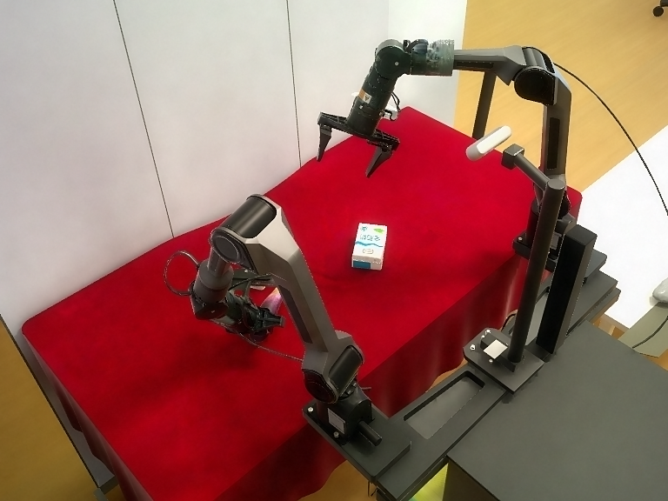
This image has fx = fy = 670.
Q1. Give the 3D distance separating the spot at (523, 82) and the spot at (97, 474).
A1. 1.52 metres.

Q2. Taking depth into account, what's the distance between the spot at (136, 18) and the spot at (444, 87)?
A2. 1.12 metres.

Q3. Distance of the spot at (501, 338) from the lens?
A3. 1.29 metres.

